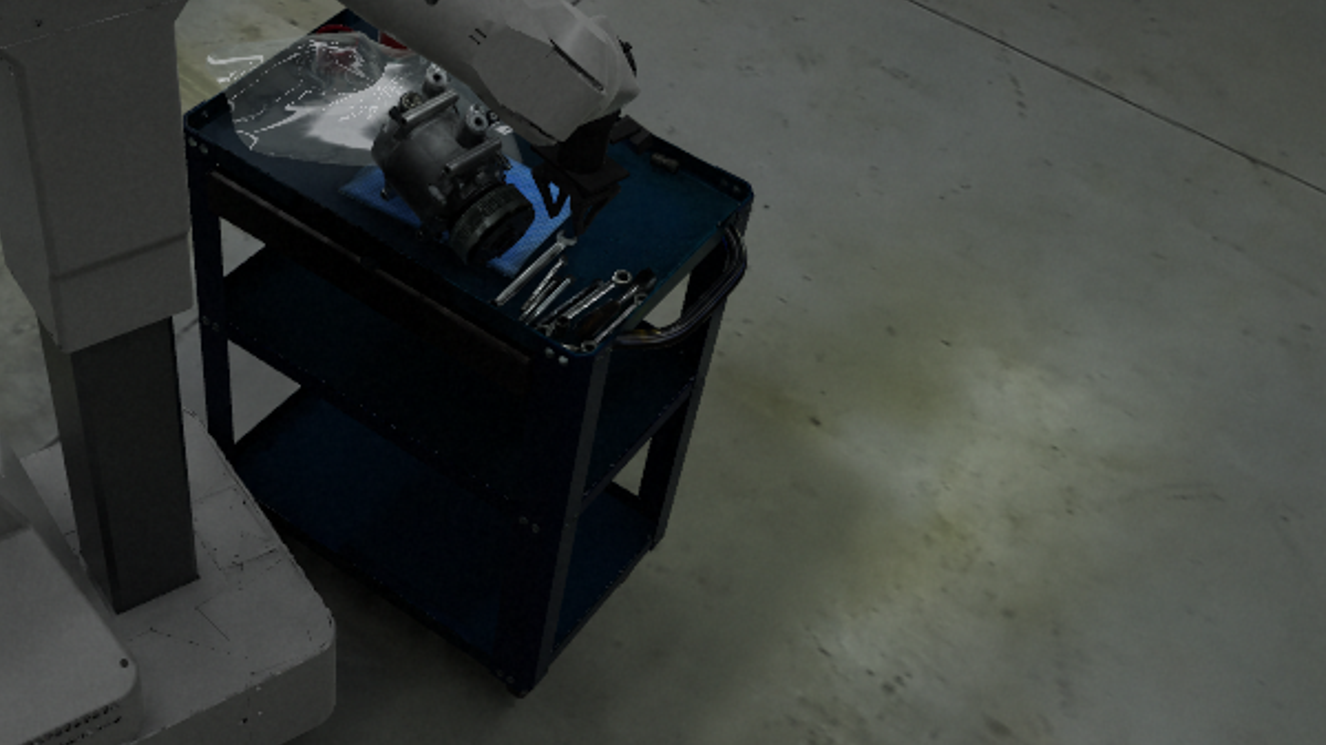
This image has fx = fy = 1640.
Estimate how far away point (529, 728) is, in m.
2.449
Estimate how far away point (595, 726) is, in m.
2.466
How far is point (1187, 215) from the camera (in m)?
3.414
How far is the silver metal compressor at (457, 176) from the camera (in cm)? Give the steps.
Physical span ≈ 20.9 cm
Edge pixels: (389, 113), (521, 236)
Apparent span = √((521 − 389)² + (236 − 113)²) = 180 px
Depth = focal length × physical span ÷ apparent span = 1640 × 20.9 ÷ 180 = 190.4 cm
